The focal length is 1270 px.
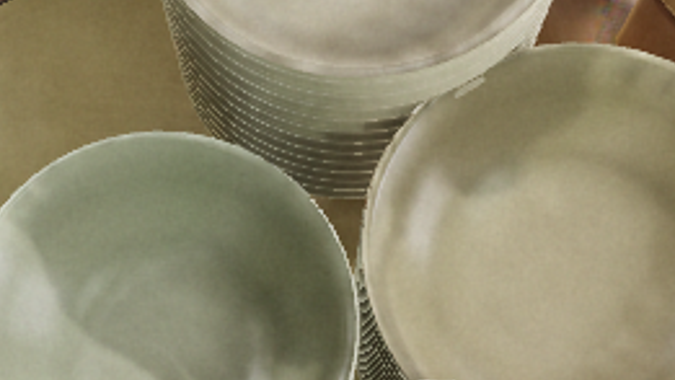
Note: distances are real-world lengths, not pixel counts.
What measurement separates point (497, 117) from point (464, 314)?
0.081 meters

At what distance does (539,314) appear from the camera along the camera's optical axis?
526mm

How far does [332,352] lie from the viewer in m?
0.460

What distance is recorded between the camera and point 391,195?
1.633ft

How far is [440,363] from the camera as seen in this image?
1.636ft

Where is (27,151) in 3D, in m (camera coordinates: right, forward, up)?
(-0.174, 0.702, 0.022)

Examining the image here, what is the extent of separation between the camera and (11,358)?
47.1cm

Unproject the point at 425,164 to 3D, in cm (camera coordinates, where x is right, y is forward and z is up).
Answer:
(3.5, 51.5, 1.0)

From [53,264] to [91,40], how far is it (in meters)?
0.262

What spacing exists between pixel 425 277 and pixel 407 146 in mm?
59

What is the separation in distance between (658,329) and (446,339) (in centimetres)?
8.5

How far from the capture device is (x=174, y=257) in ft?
1.665

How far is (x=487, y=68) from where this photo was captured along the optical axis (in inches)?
19.37

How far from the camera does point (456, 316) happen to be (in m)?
0.520

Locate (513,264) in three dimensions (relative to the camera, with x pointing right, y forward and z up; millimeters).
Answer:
(72, 532, -31)

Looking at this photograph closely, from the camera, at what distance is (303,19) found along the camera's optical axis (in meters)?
0.519
